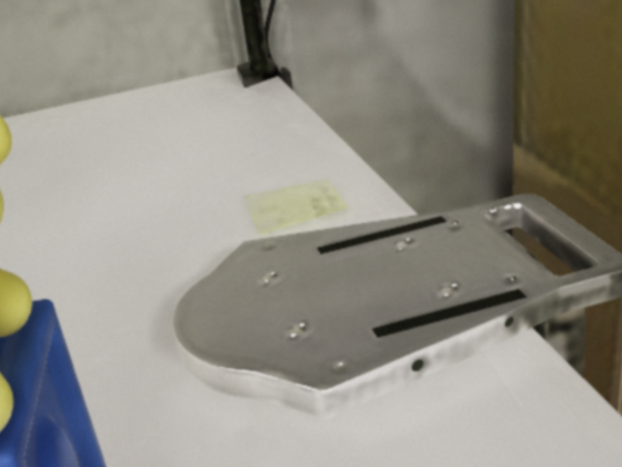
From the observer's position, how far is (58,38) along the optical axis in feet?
3.325

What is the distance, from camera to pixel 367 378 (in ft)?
1.505

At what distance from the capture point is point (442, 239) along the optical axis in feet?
1.904

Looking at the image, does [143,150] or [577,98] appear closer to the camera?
[143,150]

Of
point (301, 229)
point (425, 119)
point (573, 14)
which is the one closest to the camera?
point (301, 229)

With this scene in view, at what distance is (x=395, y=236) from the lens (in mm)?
592

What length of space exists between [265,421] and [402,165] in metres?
0.938

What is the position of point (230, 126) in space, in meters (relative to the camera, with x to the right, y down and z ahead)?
(-0.087, -0.116, 0.896)

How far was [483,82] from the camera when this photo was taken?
1.338 metres

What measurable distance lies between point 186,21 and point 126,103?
13.3 centimetres

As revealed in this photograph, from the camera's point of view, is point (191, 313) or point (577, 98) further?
point (577, 98)

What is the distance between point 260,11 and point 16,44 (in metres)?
0.303

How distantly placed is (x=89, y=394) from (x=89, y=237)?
22.4 cm

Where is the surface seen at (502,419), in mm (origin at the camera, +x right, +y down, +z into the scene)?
(101, 98, 443)

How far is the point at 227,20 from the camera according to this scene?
1.066 meters

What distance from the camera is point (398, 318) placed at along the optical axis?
19.73 inches

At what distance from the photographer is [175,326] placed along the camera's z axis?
1.705 feet
